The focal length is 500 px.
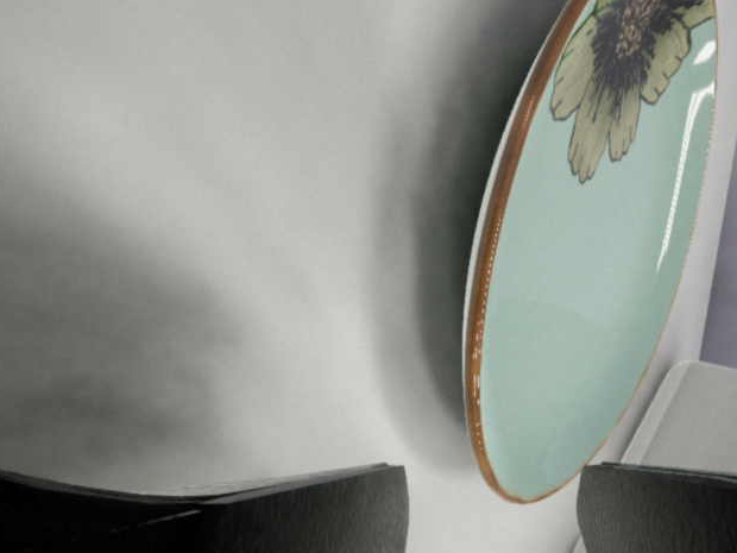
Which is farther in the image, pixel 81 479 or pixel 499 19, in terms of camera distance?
pixel 499 19

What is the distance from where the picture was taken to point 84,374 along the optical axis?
0.082 metres

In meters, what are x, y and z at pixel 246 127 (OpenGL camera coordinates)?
(-0.019, 0.024, -0.089)

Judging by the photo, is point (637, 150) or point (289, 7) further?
point (637, 150)

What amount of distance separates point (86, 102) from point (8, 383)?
0.126ft

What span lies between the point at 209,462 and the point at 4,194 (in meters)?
0.055

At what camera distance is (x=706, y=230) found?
1.211 feet

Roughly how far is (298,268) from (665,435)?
36.4cm

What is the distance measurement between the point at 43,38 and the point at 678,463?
403mm

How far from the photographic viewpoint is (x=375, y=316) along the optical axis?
121 mm

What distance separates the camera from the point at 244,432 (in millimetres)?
104

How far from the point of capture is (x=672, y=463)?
326 millimetres

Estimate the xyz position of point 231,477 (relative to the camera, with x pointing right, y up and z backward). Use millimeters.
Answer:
(-26, -40, -104)

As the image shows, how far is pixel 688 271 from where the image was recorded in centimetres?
36.1

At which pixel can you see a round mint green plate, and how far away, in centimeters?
[646,80], 17.8 centimeters

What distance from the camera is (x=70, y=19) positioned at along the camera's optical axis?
71mm

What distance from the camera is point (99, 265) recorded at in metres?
0.079

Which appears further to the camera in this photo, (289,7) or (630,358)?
(630,358)
